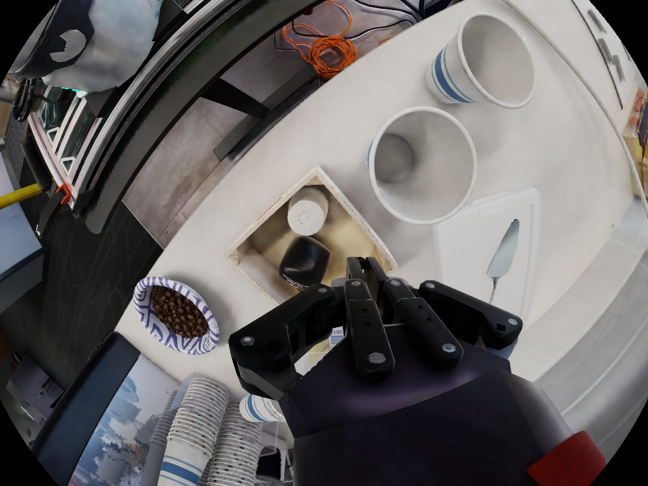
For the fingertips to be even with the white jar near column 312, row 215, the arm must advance 84 mm.
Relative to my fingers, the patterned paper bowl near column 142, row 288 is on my left.
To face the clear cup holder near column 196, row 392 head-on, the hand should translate 259 mm to the left and 309 mm down.
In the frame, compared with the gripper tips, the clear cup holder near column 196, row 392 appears lower.
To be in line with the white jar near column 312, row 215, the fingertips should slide 32 mm to the left.
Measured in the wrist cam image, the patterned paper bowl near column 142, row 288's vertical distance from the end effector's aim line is 83 mm down.
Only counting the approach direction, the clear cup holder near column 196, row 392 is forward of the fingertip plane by 109 mm.
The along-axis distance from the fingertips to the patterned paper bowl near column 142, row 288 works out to 110 mm.
